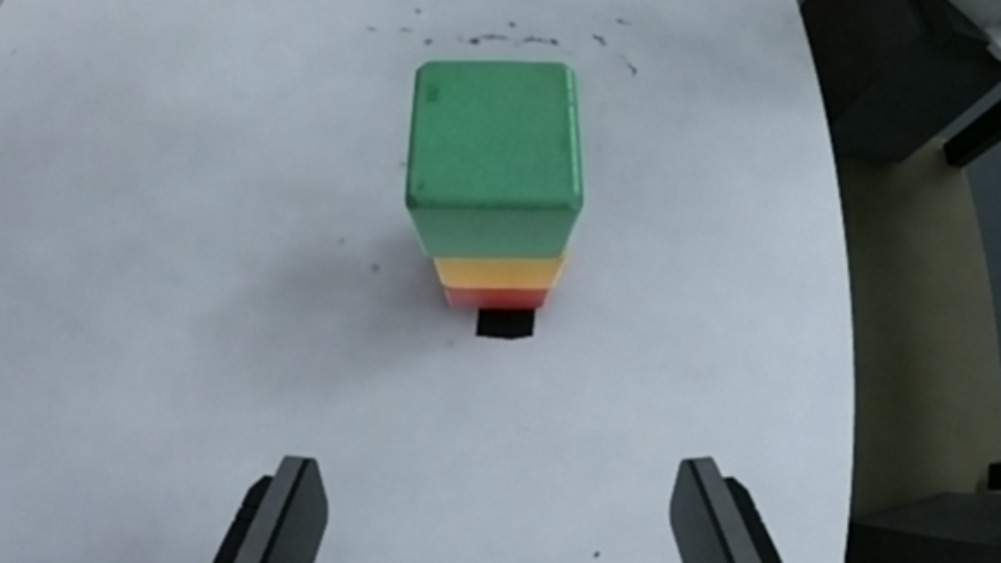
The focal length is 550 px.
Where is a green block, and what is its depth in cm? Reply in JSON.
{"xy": [477, 132], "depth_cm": 14.8}
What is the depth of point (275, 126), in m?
0.312
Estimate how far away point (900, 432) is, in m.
0.410
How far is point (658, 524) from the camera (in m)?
0.244
